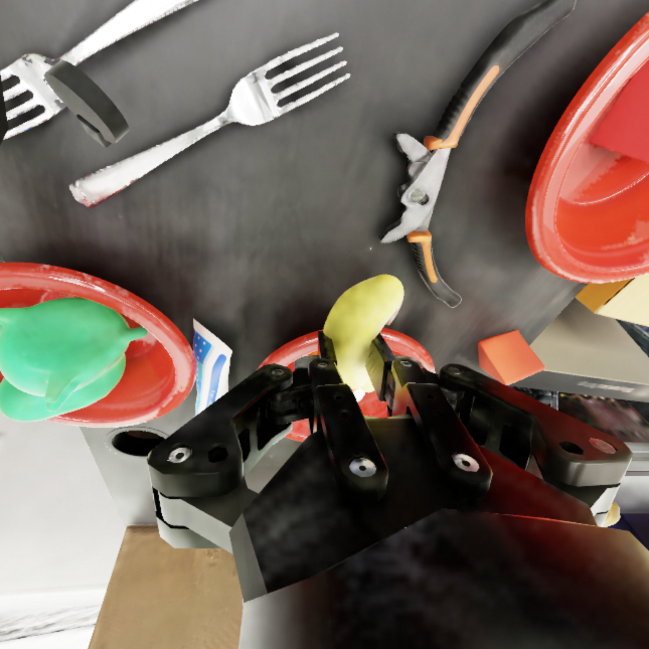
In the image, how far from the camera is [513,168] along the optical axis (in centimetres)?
21.8

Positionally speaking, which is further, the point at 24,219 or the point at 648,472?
the point at 648,472

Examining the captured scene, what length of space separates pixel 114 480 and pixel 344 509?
54.8cm

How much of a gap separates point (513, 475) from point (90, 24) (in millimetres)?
261

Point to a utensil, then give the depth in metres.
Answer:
[258, 96], 0.169 metres

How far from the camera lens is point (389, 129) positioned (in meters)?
0.19

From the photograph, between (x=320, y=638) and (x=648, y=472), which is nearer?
(x=320, y=638)

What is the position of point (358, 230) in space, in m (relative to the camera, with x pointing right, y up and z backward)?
(0.027, 0.075, -0.237)

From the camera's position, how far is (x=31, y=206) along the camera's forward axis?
0.650 feet

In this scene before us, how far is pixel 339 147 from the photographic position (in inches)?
7.68

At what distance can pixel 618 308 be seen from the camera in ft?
0.95

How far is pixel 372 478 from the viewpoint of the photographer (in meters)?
0.07

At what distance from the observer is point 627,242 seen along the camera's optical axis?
23.1 cm

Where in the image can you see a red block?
(506, 349)

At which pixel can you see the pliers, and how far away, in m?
(455, 122), 0.179 m

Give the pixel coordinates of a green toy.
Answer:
[61, 351]

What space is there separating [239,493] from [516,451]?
9.7cm

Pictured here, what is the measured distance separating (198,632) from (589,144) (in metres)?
0.80

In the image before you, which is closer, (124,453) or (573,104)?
(573,104)

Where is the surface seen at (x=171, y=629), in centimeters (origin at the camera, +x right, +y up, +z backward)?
(-24.7, -48.8, -51.7)

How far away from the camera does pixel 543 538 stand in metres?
0.04
